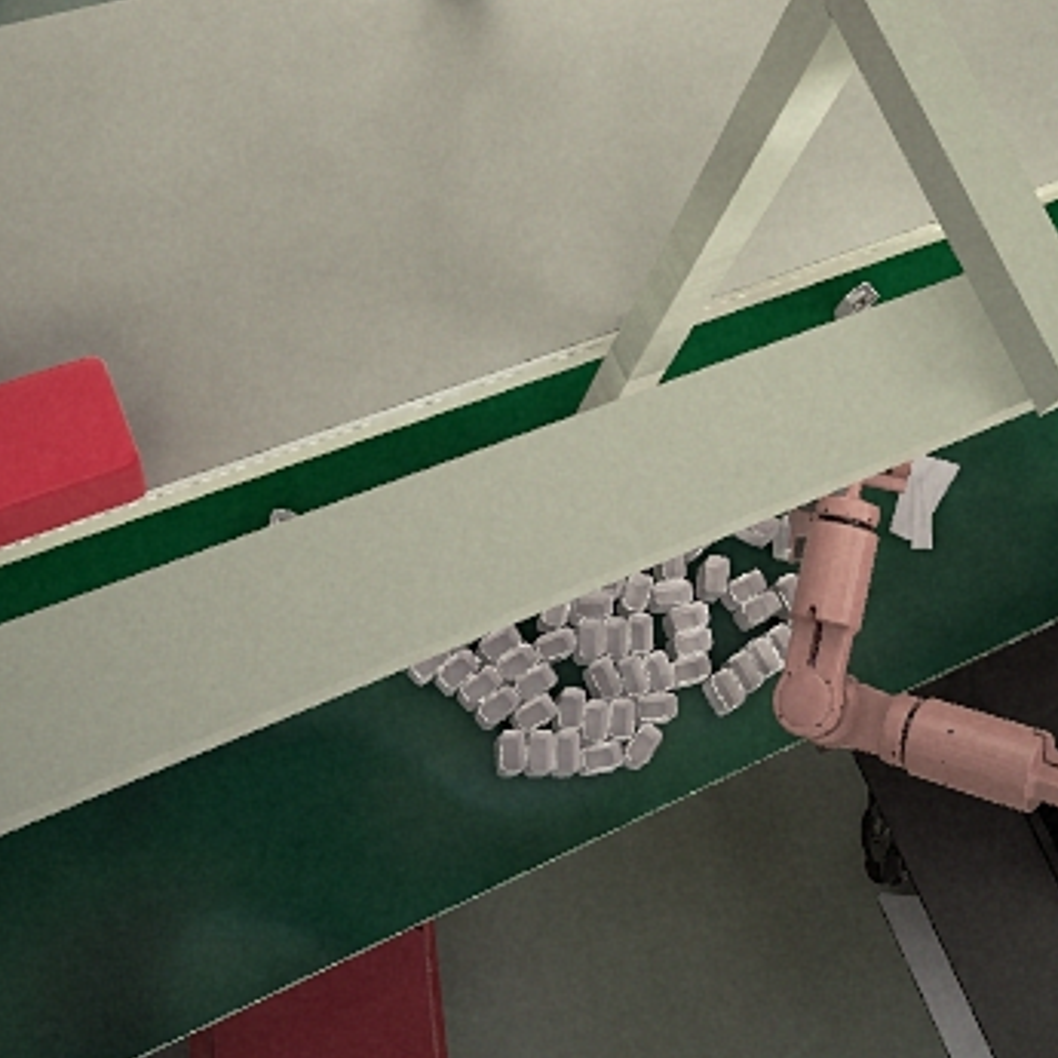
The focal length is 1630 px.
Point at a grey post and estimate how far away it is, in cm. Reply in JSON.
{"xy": [734, 173], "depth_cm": 114.1}
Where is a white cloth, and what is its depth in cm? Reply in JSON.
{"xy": [918, 489], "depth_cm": 202.4}
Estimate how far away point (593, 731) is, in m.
1.81
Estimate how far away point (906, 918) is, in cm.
242.0
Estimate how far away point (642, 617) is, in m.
1.84
